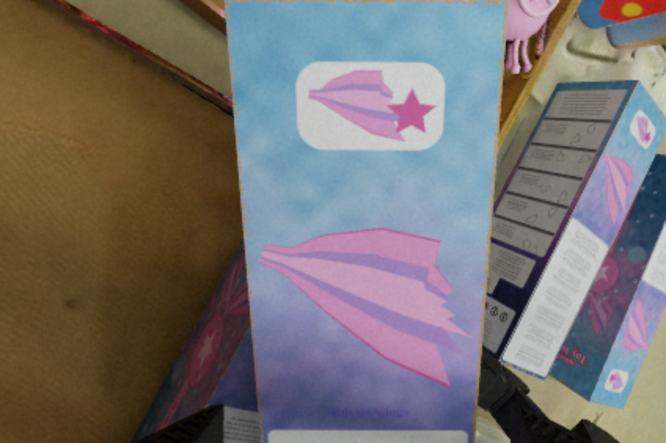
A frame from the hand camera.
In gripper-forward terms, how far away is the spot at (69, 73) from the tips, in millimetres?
97 millimetres

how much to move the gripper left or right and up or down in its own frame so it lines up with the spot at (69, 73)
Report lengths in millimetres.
205 millimetres left; 174 millimetres up

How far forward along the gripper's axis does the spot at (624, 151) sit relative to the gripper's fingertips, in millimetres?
258 millimetres

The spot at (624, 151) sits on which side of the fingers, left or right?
Right

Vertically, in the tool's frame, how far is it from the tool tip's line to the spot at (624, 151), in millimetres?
137 millimetres up

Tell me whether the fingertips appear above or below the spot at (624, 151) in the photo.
Below

